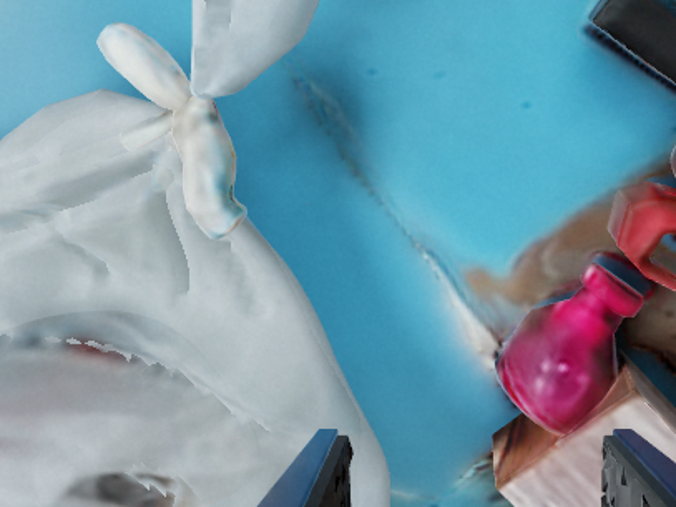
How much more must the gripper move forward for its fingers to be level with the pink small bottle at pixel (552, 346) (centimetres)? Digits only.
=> 8.4
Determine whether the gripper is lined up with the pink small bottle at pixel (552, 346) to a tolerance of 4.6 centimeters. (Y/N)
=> Y
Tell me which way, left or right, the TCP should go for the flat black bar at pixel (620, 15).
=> right
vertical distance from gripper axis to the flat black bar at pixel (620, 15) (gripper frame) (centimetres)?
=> up 10.2
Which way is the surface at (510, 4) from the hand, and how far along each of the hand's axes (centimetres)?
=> right 1.2, then up 10.7, then forward 6.3
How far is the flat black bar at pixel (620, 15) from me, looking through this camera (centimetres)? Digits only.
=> 22.8
